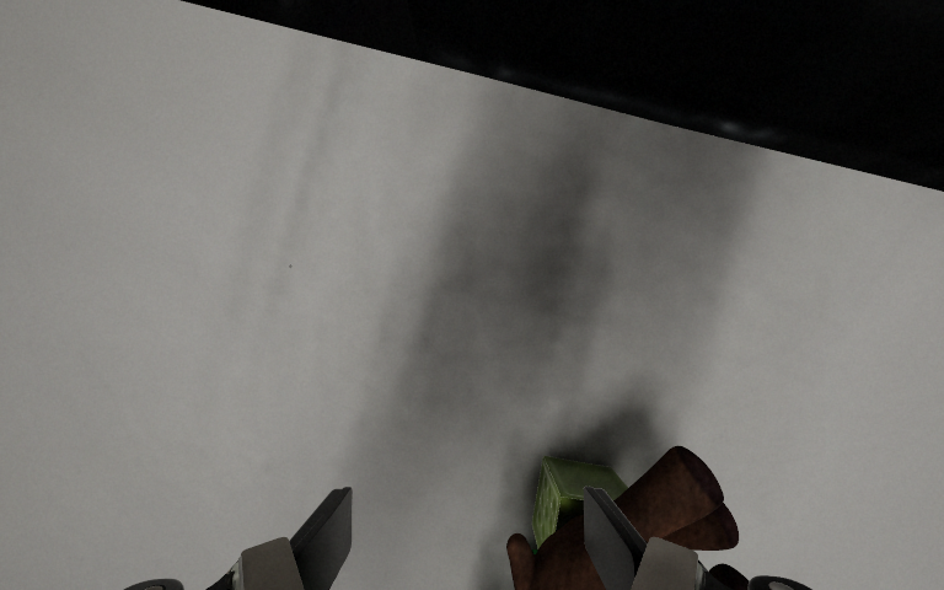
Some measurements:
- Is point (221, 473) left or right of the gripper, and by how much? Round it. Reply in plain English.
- Just about 0.20 m to the left.
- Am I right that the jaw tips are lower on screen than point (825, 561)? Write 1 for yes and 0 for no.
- 0.
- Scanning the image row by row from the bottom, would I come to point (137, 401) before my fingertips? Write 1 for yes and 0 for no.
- 0.
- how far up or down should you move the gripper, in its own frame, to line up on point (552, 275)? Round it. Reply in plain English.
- The gripper's vertical error to point (552, 275), expressed in its own frame, is 0.10 m up.
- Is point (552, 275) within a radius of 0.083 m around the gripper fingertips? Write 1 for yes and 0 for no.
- 0
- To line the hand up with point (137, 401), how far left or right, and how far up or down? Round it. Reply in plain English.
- 0.26 m to the left and 0.01 m up, roughly.
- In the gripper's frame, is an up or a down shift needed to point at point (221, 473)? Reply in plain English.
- In the gripper's own frame, pointing straight at point (221, 473) requires the gripper to move down.
